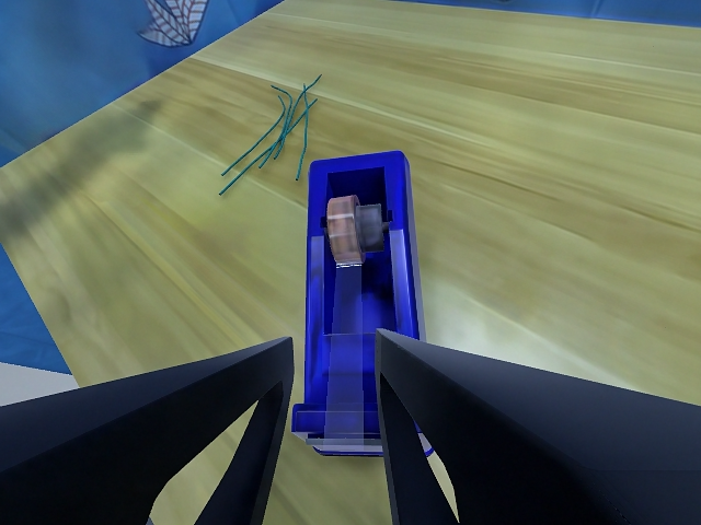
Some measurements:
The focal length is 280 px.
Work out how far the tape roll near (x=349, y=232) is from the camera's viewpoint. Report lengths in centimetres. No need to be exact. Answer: 13 cm
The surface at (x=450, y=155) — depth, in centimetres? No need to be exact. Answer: 24 cm
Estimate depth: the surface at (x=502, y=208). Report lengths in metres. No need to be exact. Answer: 0.21 m
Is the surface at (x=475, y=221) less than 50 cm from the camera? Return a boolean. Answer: True
